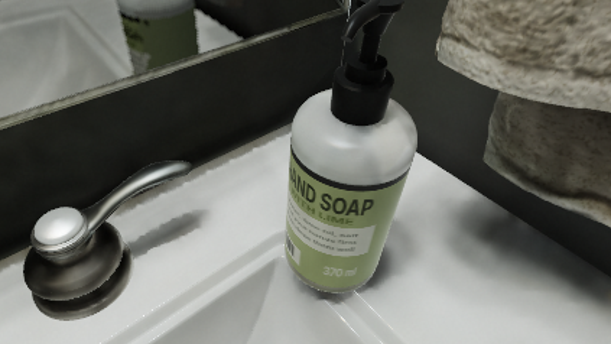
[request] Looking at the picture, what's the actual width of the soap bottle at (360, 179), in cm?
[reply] 6.2 centimetres
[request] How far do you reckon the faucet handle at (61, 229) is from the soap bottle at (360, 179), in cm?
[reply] 17.2 centimetres
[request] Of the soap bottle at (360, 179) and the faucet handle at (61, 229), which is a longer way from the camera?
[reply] the faucet handle
